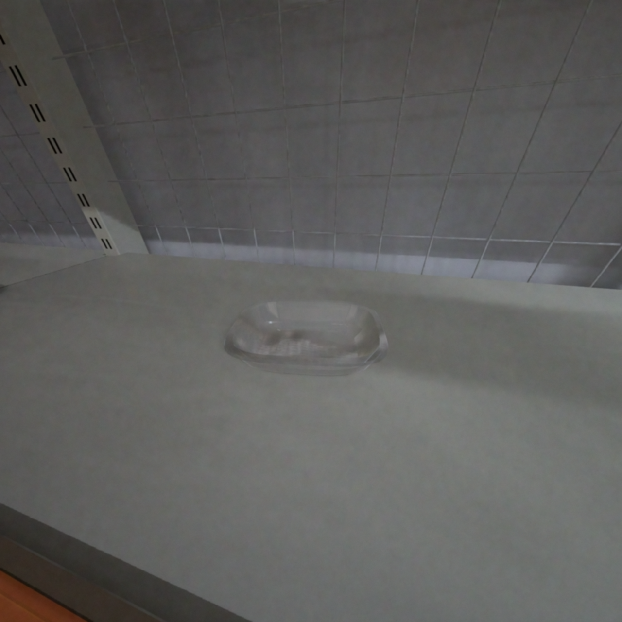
The vector from the small clear dish at (355, 342) to the spot at (499, 283) has a length of 21.8 cm.
Seen from the camera, the spot at (499, 283) lies at a depth of 25.0 cm.
Between the small clear dish at (355, 342) and the spot at (424, 175), the greater distance from the camera belongs to the spot at (424, 175).
Comparing the spot at (4, 408) and the spot at (440, 464), the more distant object is the spot at (4, 408).
In terms of distance to the camera, between the spot at (304, 22) and the spot at (471, 341) the larger belongs to the spot at (304, 22).
The photo places the spot at (25, 62) at a depth of 24.9 cm.
